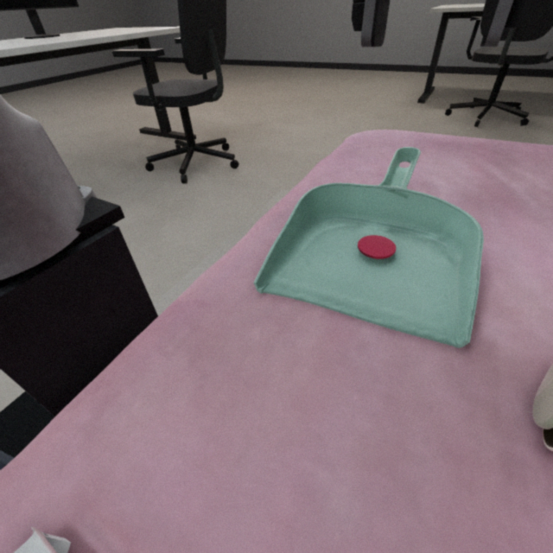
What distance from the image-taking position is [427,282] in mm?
222

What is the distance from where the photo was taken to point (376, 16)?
5.76 inches

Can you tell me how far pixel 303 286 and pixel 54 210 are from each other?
0.218 meters

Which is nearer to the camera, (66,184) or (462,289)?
(462,289)

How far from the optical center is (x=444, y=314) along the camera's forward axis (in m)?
0.200

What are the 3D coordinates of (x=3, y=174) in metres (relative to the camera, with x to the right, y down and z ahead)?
(-0.197, -0.073, 0.225)

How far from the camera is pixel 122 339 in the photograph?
1.157ft

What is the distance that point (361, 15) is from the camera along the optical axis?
0.152m

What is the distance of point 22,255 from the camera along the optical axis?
242mm

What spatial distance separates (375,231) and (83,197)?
287 mm

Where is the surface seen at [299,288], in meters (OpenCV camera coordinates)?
(0.016, 0.008, 0.224)

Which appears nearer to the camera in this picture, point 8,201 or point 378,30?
point 378,30

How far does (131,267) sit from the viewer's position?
13.10 inches

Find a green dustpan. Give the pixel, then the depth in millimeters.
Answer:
[430,243], 257 millimeters

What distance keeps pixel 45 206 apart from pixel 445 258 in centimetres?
32.2

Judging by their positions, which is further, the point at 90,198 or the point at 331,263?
the point at 90,198

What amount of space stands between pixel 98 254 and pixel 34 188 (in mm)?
72

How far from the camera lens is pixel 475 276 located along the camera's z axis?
0.657 ft
